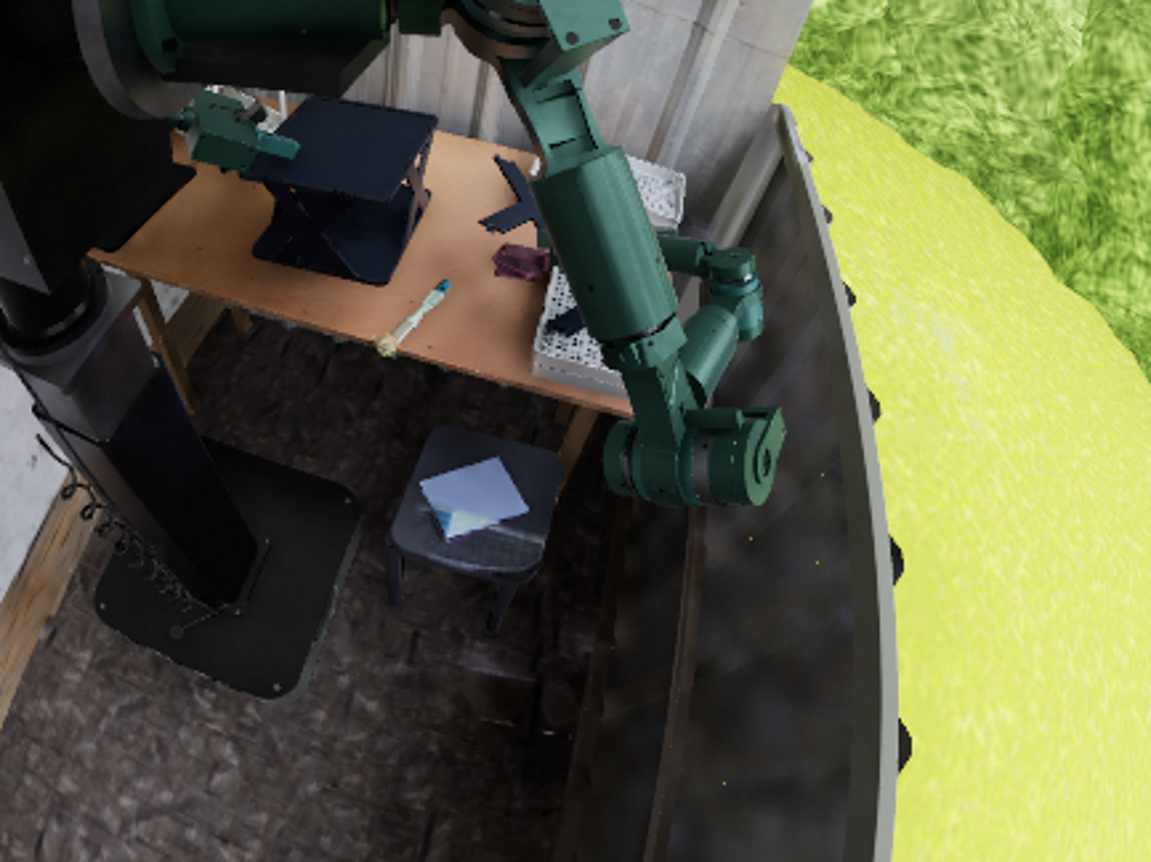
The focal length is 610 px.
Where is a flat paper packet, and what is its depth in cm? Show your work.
Location: (450, 501)
Opposite edges: (433, 510), (512, 484)
Apparent span = √((512 - 433)² + (510 - 484)²) = 83 px
Physical span ≈ 16.5 cm
Distance = focal length × physical span / apparent span = 610 × 16.5 / 83 = 121.3 cm
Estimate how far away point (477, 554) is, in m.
1.090
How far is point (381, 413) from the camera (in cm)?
177.4
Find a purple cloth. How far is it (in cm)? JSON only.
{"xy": [519, 256], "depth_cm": 102.6}
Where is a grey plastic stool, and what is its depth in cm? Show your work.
Location: (474, 557)
Opposite edges: (396, 508), (544, 547)
Apparent span = √((544 - 396)² + (547 - 508)²) = 153 px
Physical span ≈ 29.2 cm
Distance = focal length × physical span / apparent span = 610 × 29.2 / 153 = 116.4 cm
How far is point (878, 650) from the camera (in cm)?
42.1
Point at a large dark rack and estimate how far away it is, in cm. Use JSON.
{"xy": [330, 206], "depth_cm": 83.2}
